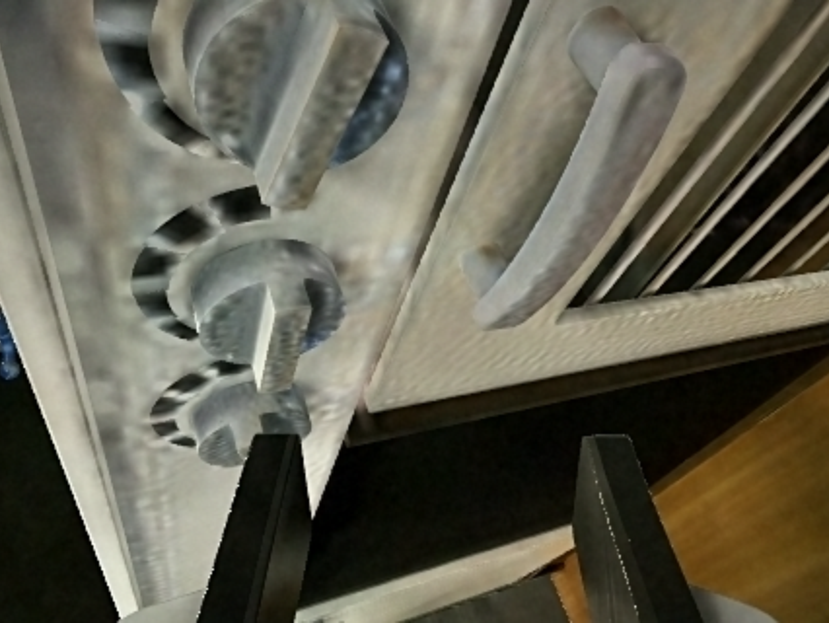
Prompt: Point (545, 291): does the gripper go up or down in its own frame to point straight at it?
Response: down

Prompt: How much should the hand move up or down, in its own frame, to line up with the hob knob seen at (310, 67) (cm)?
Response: up by 5.6

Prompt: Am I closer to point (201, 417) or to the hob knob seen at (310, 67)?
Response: hob knob seen at (310, 67)

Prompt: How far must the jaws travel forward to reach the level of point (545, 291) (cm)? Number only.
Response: 8.3

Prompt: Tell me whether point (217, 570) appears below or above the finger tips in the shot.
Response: Below

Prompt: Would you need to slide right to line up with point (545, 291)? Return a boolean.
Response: True

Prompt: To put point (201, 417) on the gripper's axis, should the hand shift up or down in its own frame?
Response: down

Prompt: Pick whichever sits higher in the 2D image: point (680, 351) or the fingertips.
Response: Point (680, 351)

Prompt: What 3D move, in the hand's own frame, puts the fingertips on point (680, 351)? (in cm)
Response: right by 13.6, down by 12.8 and forward by 22.1

